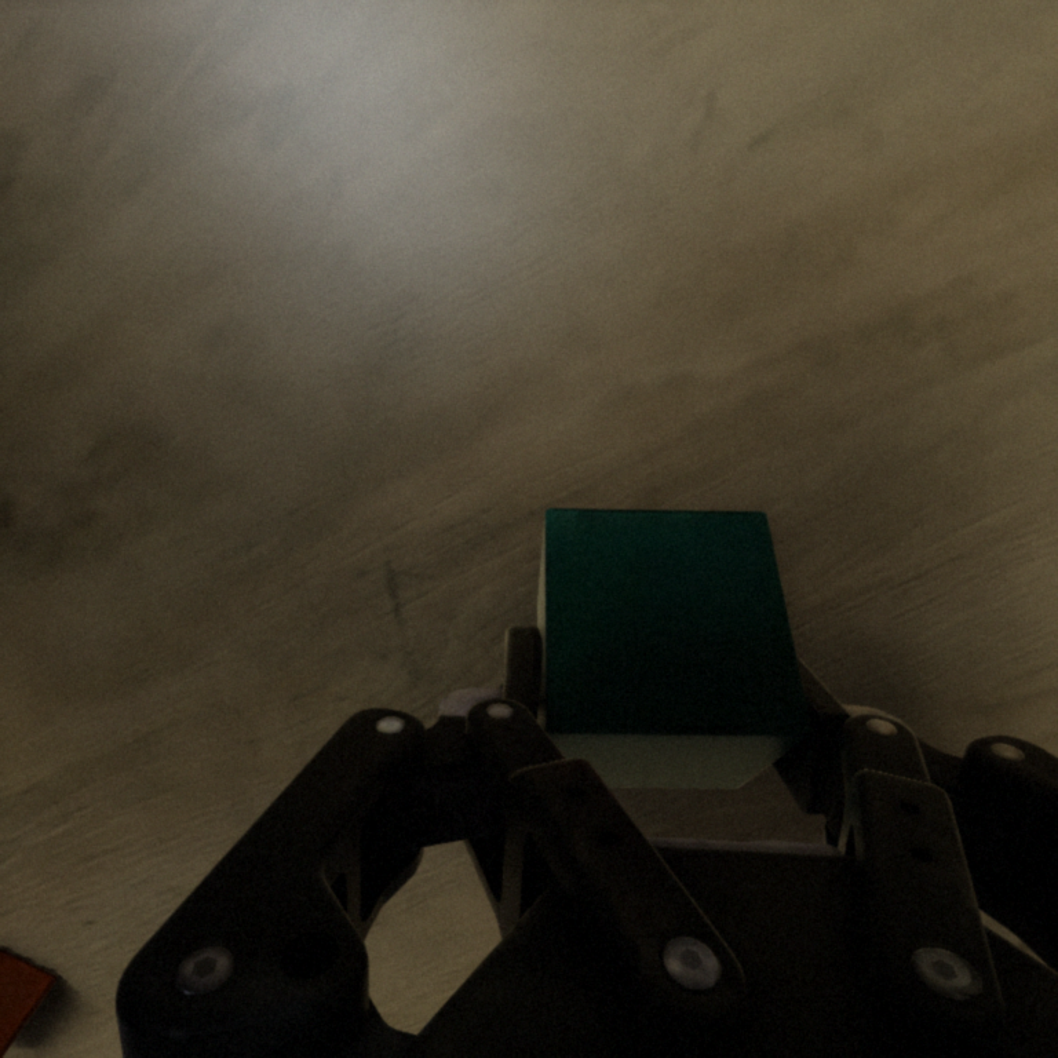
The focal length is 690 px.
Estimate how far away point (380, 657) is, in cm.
22.6
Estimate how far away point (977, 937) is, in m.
0.074
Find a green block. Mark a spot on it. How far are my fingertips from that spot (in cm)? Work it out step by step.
Where the fingertips would meet: at (641, 664), depth ≈ 17.1 cm
Green block: at (703, 650), depth ≈ 13.7 cm
Ahead = object depth - fingertip depth = 13.7 - 17.1 = -3.4 cm
Right of the fingertips ≈ 0.7 cm
Down from the fingertips ≈ -0.9 cm
Total distance = √(ahead² + right² + down²) = √((-3.4)² + 0.7² + (-0.9)²) = 3.6 cm
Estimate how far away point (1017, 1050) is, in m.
0.068
